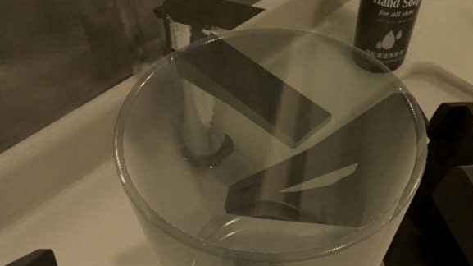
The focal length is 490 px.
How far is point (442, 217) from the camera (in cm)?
21.3
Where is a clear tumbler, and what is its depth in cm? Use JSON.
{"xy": [255, 128], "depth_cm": 15.1}
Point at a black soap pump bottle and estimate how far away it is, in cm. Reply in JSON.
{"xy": [381, 27], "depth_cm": 48.6}
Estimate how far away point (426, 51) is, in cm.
55.8
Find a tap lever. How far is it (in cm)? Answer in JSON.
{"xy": [202, 5], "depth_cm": 33.6}
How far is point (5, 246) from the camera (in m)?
0.412
